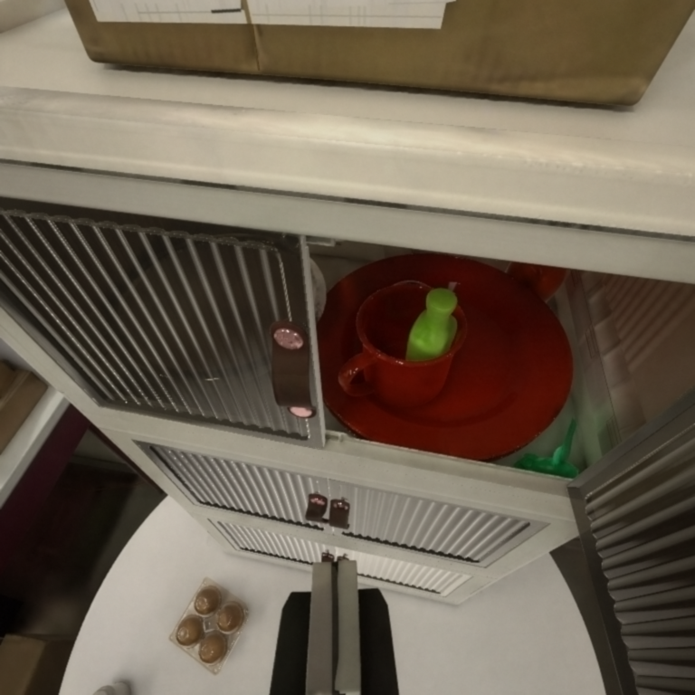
[request] Looking at the image, is the surface at (683, 262) situated on the gripper's left or right?
[reply] In the photo, the surface at (683, 262) is found to the right of the gripper.
[request] Along the gripper's forward direction, how far do the fingertips have left to the red mug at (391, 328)?
[reply] The remaining forward travel before the fingers are even with the red mug is 299 mm.
[request] Which of the two, the surface at (534, 216) or the surface at (151, 44), is closer to the fingers of the gripper?
[reply] Of the two candidates, the surface at (534, 216) and the surface at (151, 44), the one nearest the TCP is the surface at (534, 216).
[request] how much do we shift the wrist sideways to center the fingers on the red mug
[reply] The left/right displacement of the red mug relative to the tool tip is 46 mm to the right.
[request] Need the vertical delta between the gripper's pointing axis and the red mug in end-effector coordinates.
[reply] Viewed through the wrist-mounted camera, the red mug is displaced vertically from the gripper's boresight by 30 mm up.
